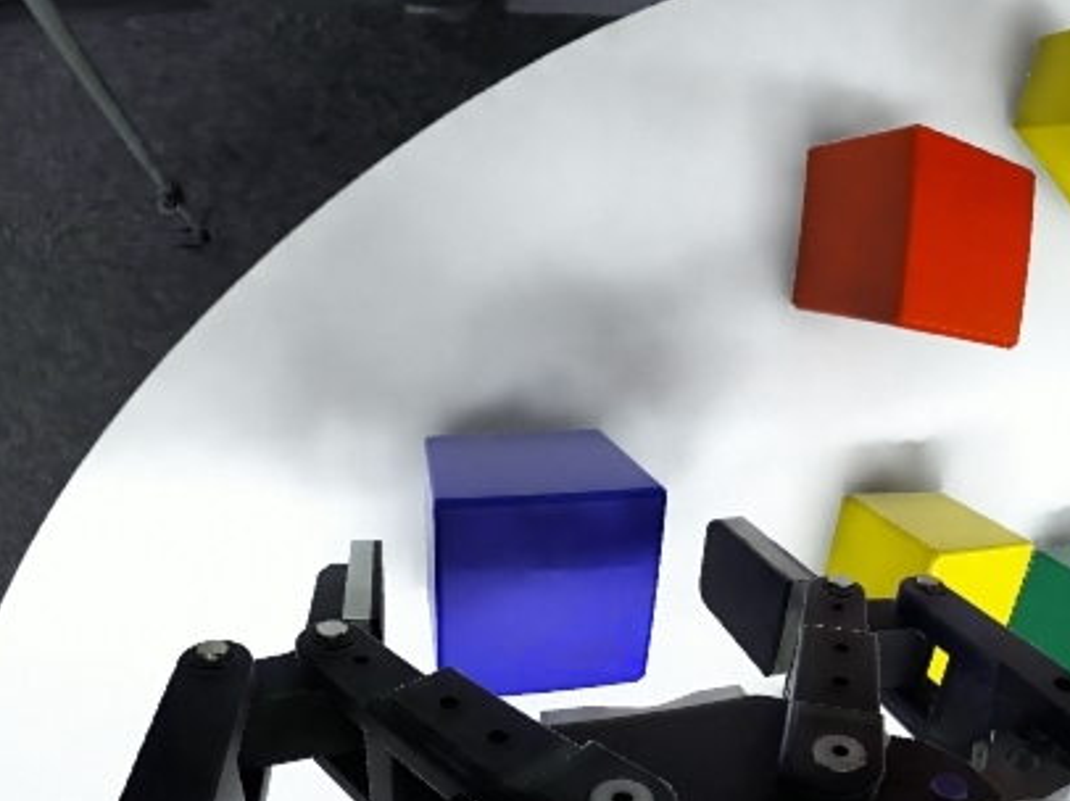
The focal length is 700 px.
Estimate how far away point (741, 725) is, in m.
0.08
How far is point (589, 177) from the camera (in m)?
0.17
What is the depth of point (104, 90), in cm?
52.6
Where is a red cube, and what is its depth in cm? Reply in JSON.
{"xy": [878, 204], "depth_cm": 14.4}
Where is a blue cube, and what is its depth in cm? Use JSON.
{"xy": [570, 520], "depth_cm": 13.7}
